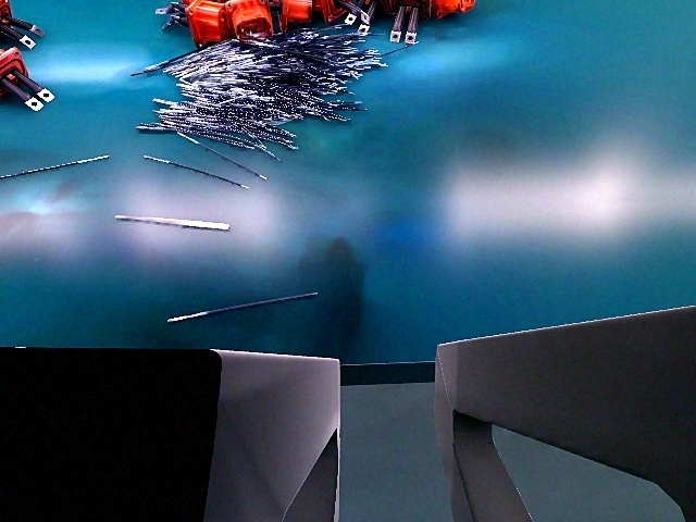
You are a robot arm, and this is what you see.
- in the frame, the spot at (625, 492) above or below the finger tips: below
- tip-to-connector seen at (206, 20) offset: 13.5cm to the left; 17.9cm up; 38.8cm forward
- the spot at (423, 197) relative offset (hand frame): 4.8cm to the right; 2.4cm up; 27.6cm forward
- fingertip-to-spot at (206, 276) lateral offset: 10.1cm to the left
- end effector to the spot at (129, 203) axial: 28.0cm
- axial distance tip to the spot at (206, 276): 23.5cm
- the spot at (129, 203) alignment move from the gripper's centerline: 16.8cm to the left; 1.9cm up
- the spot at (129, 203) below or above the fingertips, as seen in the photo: above
